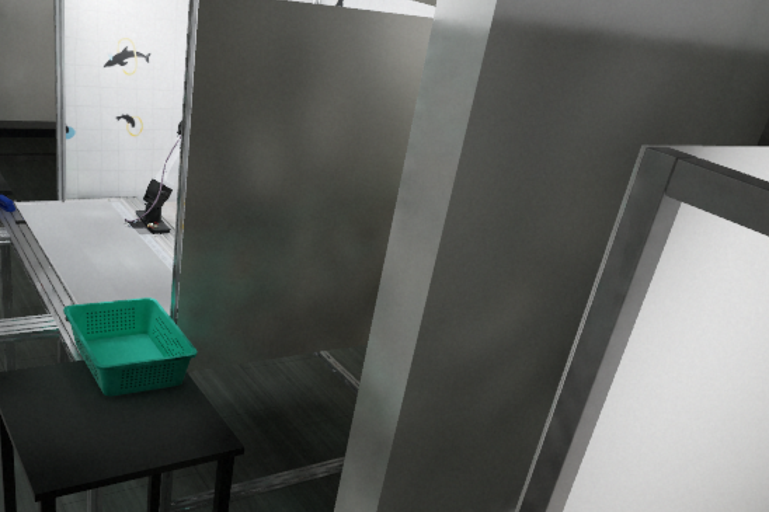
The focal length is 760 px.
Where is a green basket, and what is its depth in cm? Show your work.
Location: (129, 342)
Edge pixels: (80, 352), (184, 335)
Size in pixels = √((184 - 80)² + (352 - 335)²) = 105 px
Real size ≈ 27.0 cm
Distance = focal length · real size / size in pixels = 760 · 27.0 / 105 = 195.4 cm
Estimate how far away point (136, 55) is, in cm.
291.7
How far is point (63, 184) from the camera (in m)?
2.978
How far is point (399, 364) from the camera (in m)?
2.115
